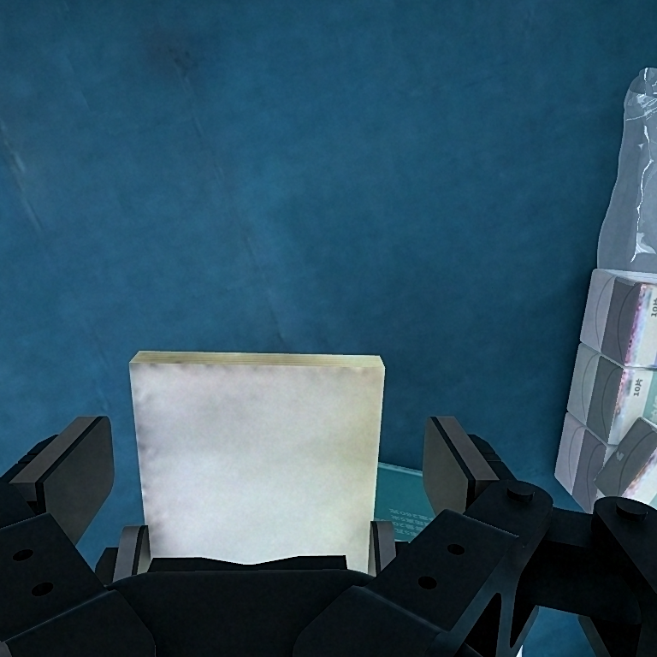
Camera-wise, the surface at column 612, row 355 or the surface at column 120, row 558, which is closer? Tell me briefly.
Closer: the surface at column 120, row 558

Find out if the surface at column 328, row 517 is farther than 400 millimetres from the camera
No.

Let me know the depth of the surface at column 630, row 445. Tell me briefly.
328 millimetres from the camera.

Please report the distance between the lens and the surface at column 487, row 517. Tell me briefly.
95 millimetres or so.

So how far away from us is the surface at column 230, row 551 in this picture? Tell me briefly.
171 millimetres from the camera.

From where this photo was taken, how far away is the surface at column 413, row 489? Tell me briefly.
Somewhere near 367 millimetres.

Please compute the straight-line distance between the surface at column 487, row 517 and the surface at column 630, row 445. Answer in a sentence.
I'd say 285 millimetres.

